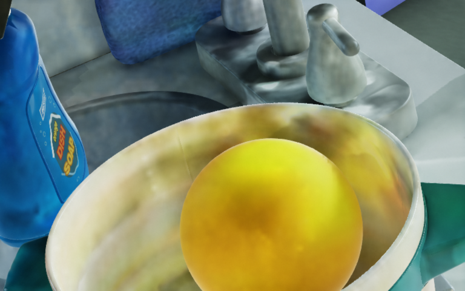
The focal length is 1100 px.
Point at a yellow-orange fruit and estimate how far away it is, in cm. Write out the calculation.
Position in the image: (250, 244)
Endpoints: (181, 214), (361, 214)
Size in the image = 361 - 181 = 180 px
Real size ~ 6.1 cm
Distance = focal length * real size / size in the image = 1100 * 6.1 / 180 = 37.3 cm
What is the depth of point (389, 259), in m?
0.314
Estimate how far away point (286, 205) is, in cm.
35.3
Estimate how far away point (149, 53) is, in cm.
63.3
